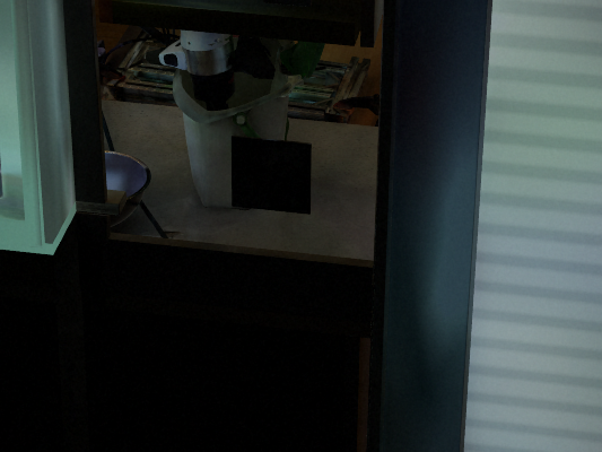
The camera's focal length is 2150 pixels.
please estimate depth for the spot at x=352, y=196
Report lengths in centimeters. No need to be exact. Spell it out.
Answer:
Three hundred seventy-eight centimetres
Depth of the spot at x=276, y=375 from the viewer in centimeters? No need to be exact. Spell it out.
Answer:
Three hundred fifty-seven centimetres
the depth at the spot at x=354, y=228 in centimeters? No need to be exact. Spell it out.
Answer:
Three hundred sixty-eight centimetres
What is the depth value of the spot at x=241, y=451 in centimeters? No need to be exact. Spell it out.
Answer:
Three hundred sixty-seven centimetres
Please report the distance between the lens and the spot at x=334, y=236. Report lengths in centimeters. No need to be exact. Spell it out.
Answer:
Three hundred sixty-six centimetres
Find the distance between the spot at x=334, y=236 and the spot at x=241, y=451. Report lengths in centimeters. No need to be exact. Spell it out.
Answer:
Forty centimetres
